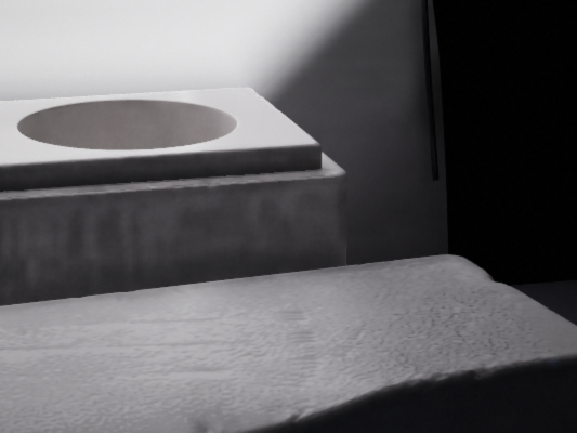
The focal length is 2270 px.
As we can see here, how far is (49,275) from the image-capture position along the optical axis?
3.158 feet

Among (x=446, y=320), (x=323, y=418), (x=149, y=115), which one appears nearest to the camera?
(x=323, y=418)

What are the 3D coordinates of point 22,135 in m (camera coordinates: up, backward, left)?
(0.036, -1.005, 0.118)

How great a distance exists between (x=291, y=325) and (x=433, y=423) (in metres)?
0.08

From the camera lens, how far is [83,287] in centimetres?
96.8

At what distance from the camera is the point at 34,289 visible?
96.3 centimetres

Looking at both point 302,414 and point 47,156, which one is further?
point 47,156

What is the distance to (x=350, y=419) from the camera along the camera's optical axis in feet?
2.73

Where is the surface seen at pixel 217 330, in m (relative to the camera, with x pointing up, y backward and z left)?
(-0.045, -0.899, 0.028)

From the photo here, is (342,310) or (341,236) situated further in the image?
(341,236)

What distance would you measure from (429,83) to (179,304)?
0.33 metres

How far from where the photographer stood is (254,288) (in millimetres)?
945

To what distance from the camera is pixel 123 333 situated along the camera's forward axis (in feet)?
2.94

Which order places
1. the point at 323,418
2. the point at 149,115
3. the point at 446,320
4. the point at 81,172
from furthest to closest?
the point at 149,115 → the point at 81,172 → the point at 446,320 → the point at 323,418

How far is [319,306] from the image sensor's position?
0.92 meters

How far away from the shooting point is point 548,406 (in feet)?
2.84

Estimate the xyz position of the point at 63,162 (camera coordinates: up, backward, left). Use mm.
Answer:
(23, -963, 95)

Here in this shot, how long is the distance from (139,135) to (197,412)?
0.27m

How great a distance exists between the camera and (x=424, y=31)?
3.949 ft

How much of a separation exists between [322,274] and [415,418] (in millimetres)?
135

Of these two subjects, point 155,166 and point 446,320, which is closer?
point 446,320

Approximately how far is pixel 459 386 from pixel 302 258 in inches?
6.39

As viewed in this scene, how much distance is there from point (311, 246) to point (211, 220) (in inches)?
1.85
